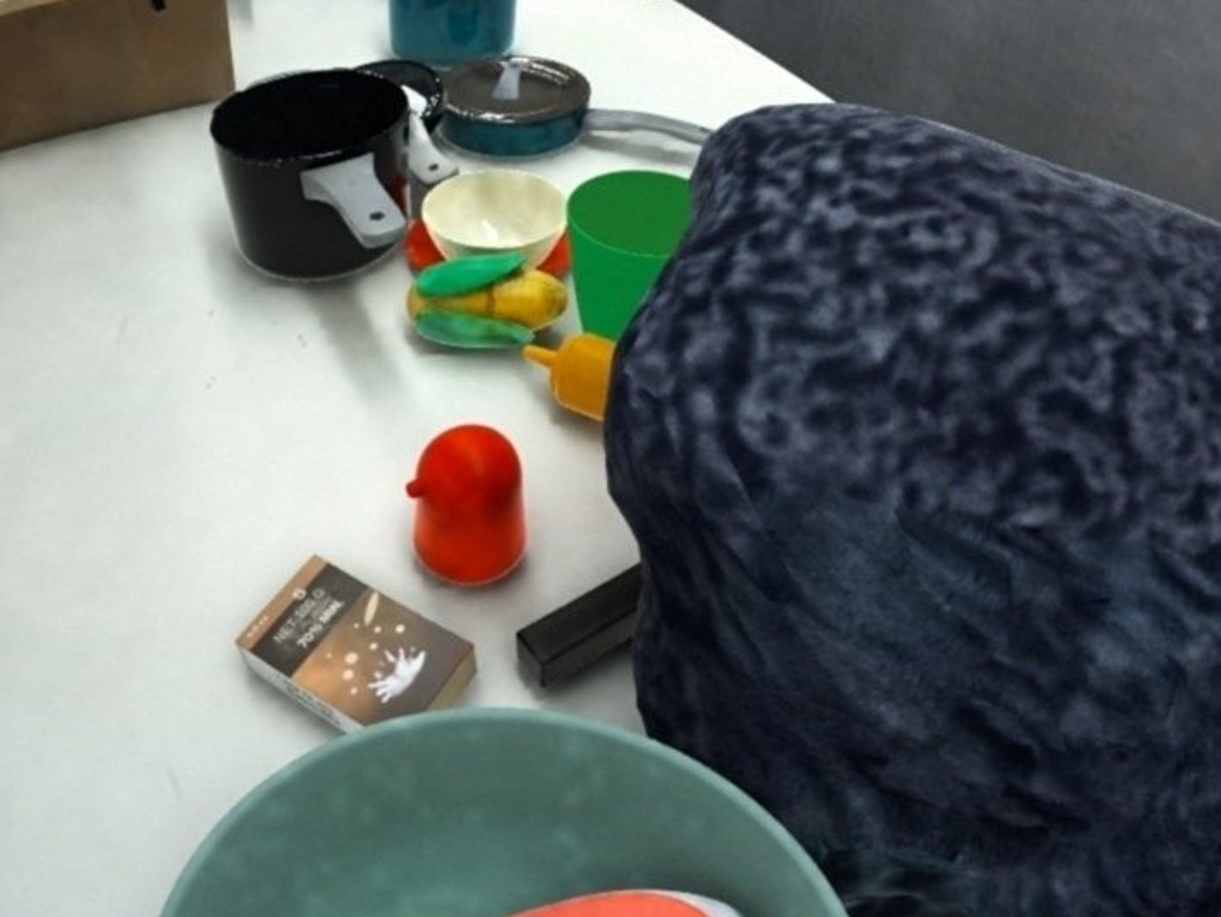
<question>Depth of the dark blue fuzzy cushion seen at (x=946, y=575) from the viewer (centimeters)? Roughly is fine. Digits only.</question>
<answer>22</answer>
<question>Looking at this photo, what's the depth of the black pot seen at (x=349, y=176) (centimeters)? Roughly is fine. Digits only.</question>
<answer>41</answer>
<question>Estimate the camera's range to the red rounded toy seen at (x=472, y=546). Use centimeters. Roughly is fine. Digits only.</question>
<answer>32</answer>
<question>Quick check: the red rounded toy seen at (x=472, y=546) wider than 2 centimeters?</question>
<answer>Yes.</answer>
